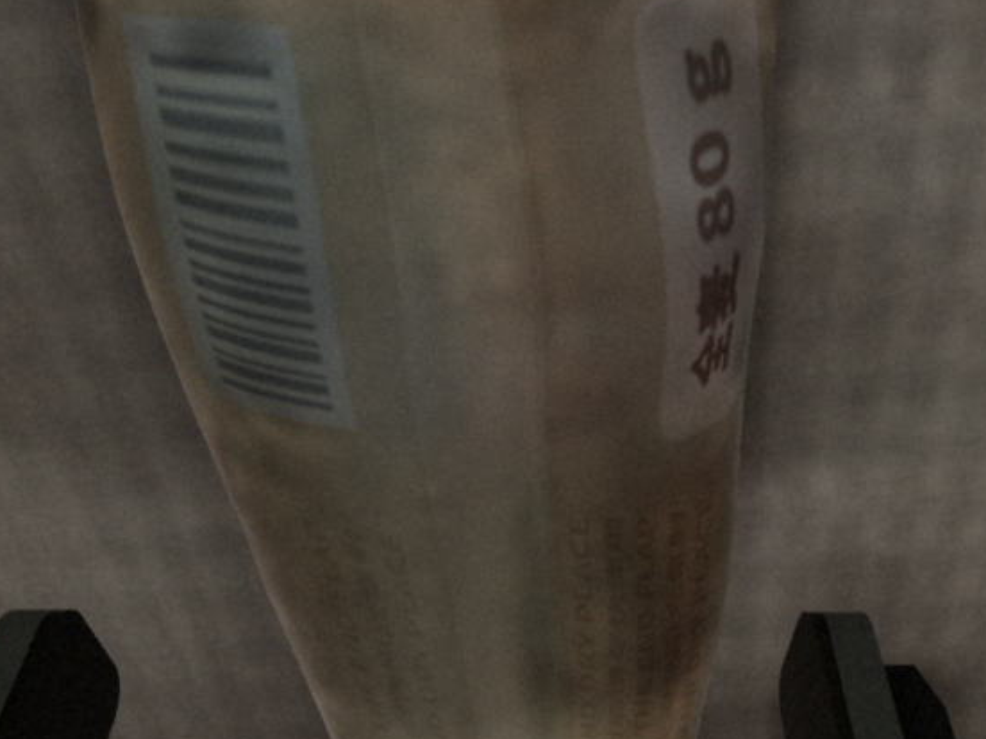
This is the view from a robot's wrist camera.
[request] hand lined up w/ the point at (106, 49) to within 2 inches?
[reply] No.
